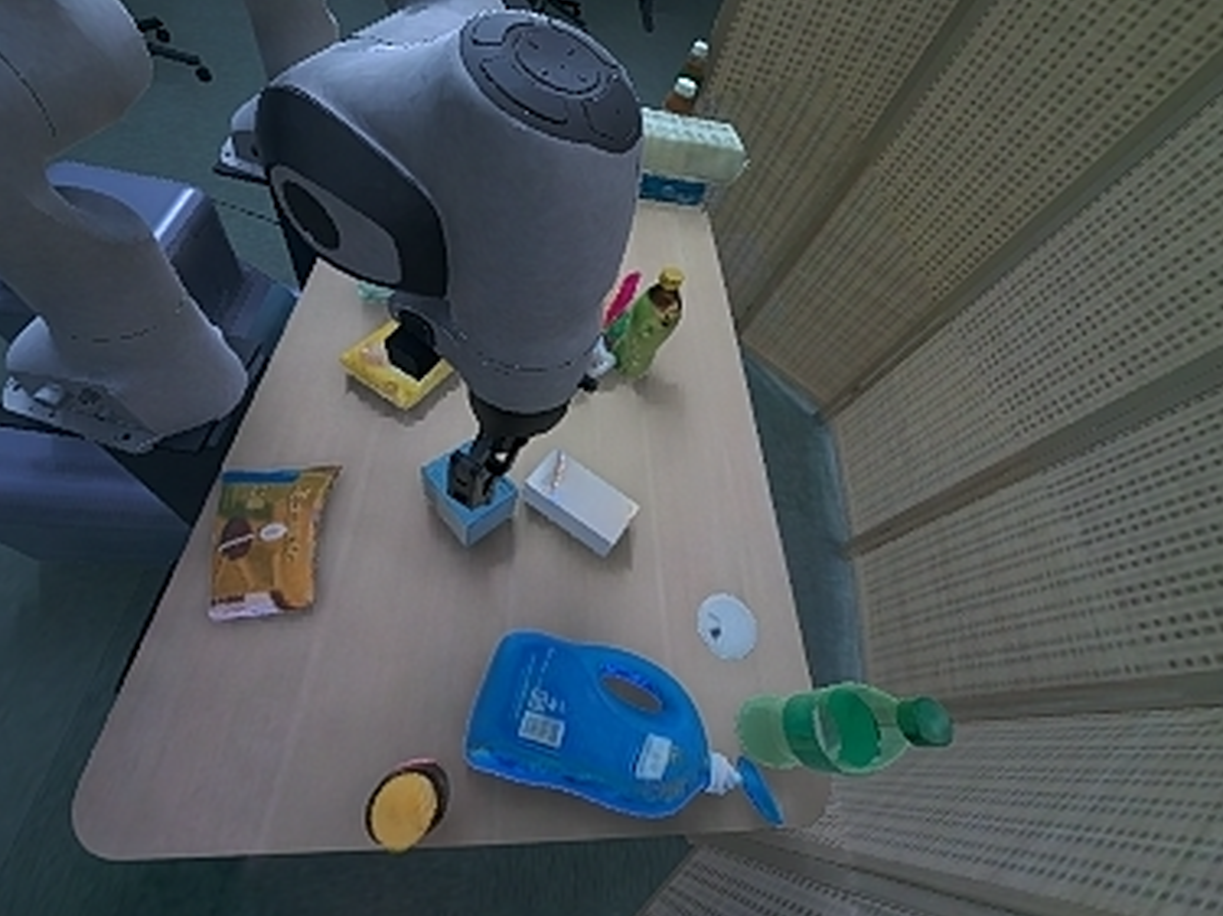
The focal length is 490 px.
<question>Estimate how far from the lens the orange snack bag at <262, 575> is. (in mm) Leave out the unit.</question>
<answer>485</answer>
<question>Estimate, in the real 3D scene, the distance from the orange snack bag at <262, 575> to the green bottle at <666, 304>. (in mm) Leave out the unit.</question>
<answer>550</answer>
<question>What length does the blue detergent bottle at <582, 735> have? (in mm) Leave out the unit.</question>
<answer>213</answer>
<question>the depth at the blue detergent bottle at <582, 735>? (in mm) Leave out the unit.</question>
<answer>423</answer>
